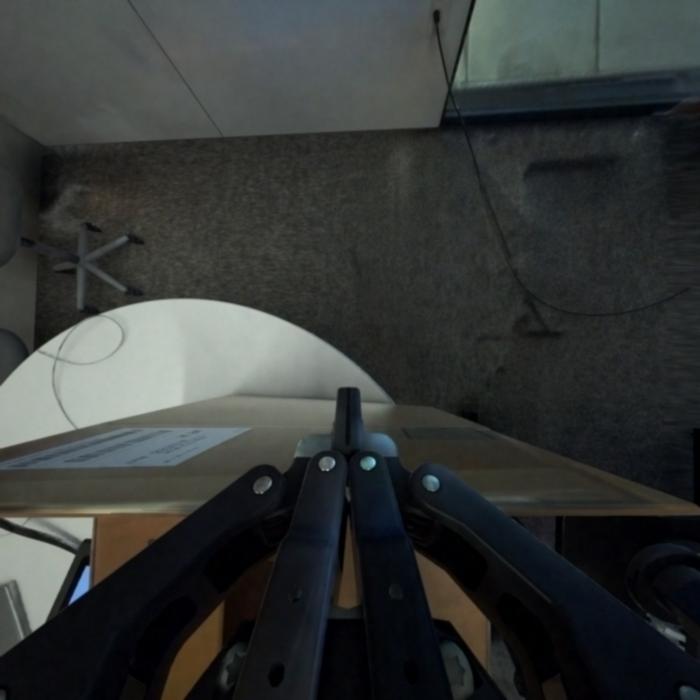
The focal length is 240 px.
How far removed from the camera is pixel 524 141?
3.947 feet

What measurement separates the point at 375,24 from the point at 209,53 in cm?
69.2

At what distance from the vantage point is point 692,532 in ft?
1.35

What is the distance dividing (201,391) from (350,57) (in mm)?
1410

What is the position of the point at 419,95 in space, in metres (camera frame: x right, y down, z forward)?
(0.321, -1.178, 1.107)

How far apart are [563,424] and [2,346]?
2.28 meters

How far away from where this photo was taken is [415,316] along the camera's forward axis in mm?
1227

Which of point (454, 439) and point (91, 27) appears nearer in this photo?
point (454, 439)

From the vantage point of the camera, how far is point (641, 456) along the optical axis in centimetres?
108.8

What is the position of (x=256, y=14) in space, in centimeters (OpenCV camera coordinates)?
(-34.3, -122.7, 87.4)

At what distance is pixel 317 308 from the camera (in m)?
1.29

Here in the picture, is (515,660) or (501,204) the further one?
(501,204)

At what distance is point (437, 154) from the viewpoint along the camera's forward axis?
1.25 meters

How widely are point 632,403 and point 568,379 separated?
287 mm

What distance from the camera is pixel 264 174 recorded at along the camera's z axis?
53.30 inches

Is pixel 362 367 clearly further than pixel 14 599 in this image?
Yes

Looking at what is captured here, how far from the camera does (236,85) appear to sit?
1114 mm
